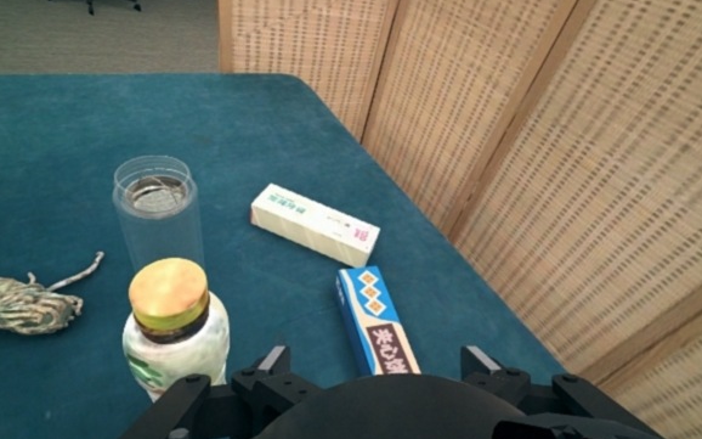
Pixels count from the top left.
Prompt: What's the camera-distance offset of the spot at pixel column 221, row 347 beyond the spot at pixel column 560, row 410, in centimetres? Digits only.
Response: 11.9

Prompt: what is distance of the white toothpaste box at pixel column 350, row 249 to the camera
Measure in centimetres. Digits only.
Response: 51.5

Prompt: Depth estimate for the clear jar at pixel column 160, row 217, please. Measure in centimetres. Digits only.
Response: 30.9

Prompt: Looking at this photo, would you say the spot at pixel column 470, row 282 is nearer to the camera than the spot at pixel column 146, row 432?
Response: no

